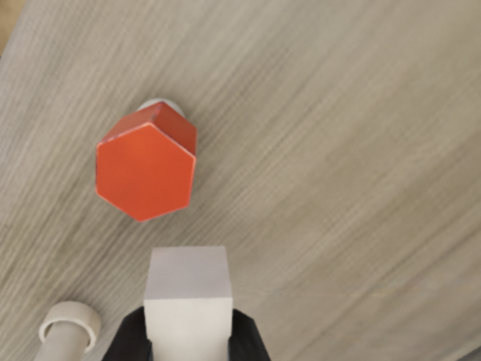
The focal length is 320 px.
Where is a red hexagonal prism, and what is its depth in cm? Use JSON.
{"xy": [132, 176], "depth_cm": 12.9}
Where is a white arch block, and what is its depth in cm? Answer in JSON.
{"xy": [197, 295], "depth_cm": 10.8}
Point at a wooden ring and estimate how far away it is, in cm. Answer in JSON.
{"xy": [77, 312], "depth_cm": 24.4}
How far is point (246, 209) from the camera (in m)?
0.218
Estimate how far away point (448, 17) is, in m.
0.170
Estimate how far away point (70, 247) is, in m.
0.231
